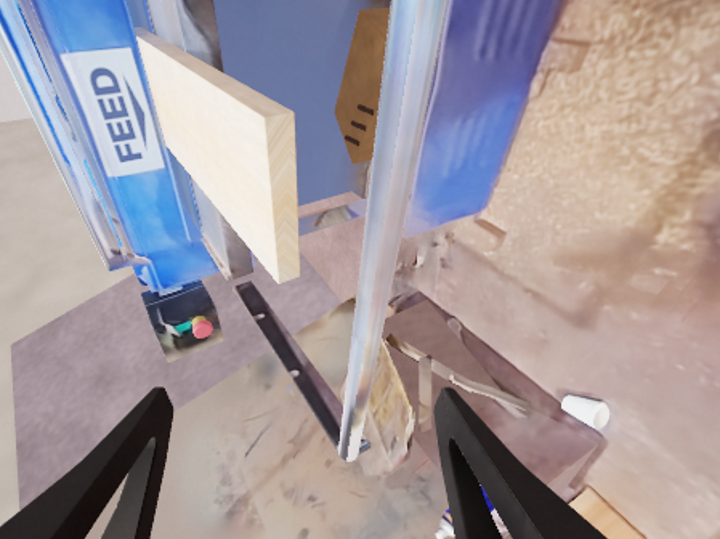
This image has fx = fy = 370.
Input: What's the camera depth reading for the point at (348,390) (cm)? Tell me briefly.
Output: Depth: 36.2 cm.
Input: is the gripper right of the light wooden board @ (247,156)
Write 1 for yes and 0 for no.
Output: 1
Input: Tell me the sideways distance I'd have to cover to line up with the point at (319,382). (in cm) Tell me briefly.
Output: 1.4 cm right or so.
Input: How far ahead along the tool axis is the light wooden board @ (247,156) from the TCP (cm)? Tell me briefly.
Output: Estimated 25.3 cm.
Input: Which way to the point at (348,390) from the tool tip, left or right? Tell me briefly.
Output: Right, no doubt.
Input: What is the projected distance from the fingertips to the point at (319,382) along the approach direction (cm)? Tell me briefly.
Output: The point at (319,382): 25.1 cm.
